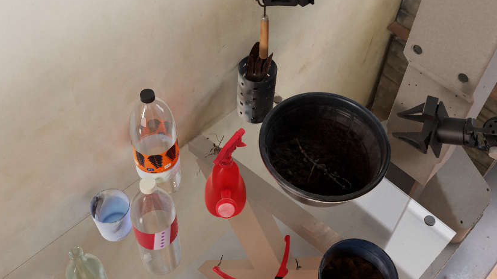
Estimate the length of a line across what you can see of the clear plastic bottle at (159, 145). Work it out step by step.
Actual size ≈ 9.9 cm
Opposite edges: (132, 150), (177, 143)
Size in pixels = √((177 − 132)² + (150 − 143)²) = 46 px
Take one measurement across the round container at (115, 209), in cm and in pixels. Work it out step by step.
Actual size ≈ 12.6 cm
Opposite edges: (108, 189), (113, 241)
Size in pixels = √((113 − 108)² + (241 − 189)²) = 52 px
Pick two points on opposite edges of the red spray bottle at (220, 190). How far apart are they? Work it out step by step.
Actual size ≈ 10.2 cm
Opposite edges: (204, 195), (245, 185)
Size in pixels = √((245 − 204)² + (195 − 185)²) = 42 px
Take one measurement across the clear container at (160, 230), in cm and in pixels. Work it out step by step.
Actual size ≈ 8.9 cm
Opposite edges: (135, 236), (178, 226)
Size in pixels = √((178 − 135)² + (236 − 226)²) = 44 px
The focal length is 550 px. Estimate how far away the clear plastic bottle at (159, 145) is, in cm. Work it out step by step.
Depth = focal length × actual size / size in pixels = 550 × 9.9 / 46 = 118.4 cm
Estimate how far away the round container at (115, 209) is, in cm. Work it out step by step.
Depth = focal length × actual size / size in pixels = 550 × 12.6 / 52 = 133.3 cm
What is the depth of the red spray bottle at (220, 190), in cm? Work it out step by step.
Depth = focal length × actual size / size in pixels = 550 × 10.2 / 42 = 133.6 cm
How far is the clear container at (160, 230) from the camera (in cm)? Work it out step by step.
Depth = focal length × actual size / size in pixels = 550 × 8.9 / 44 = 111.2 cm
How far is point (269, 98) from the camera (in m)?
1.484
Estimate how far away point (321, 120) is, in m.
1.479
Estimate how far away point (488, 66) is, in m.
1.154
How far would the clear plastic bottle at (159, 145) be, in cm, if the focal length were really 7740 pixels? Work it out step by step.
Depth = focal length × actual size / size in pixels = 7740 × 9.9 / 46 = 1665.8 cm
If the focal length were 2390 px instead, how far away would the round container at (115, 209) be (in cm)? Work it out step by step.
Depth = focal length × actual size / size in pixels = 2390 × 12.6 / 52 = 579.1 cm
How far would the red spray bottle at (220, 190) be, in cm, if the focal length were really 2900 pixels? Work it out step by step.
Depth = focal length × actual size / size in pixels = 2900 × 10.2 / 42 = 704.3 cm
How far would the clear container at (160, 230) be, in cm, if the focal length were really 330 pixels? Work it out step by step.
Depth = focal length × actual size / size in pixels = 330 × 8.9 / 44 = 66.8 cm
